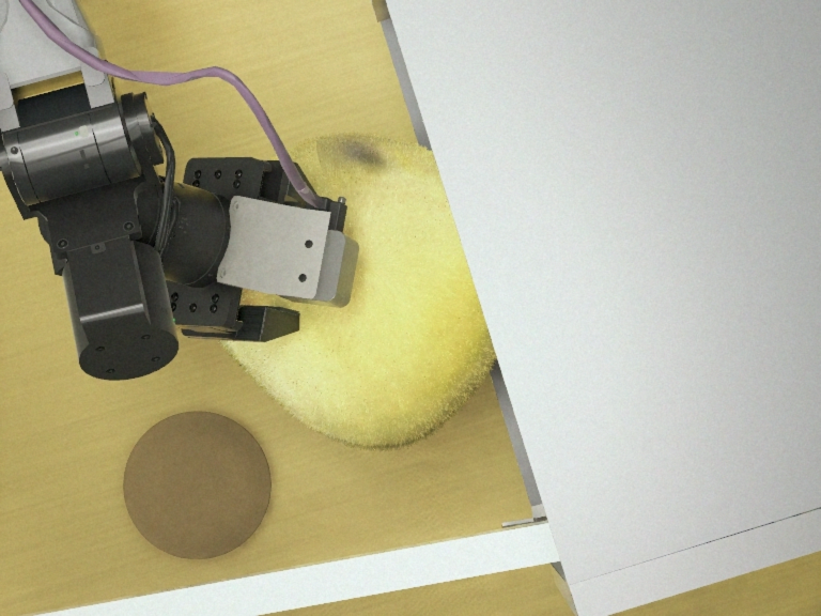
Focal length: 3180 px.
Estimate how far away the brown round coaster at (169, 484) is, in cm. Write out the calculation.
Physical size ≈ 10.1 cm
Opposite edges: (144, 537), (249, 433)
Size in the image = √((249 − 144)² + (537 − 433)²) = 148 px
Depth = focal length × physical size / size in the image = 3180 × 10.1 / 148 = 217.0 cm
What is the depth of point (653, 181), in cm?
125.0
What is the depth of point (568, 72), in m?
1.25
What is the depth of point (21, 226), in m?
2.21
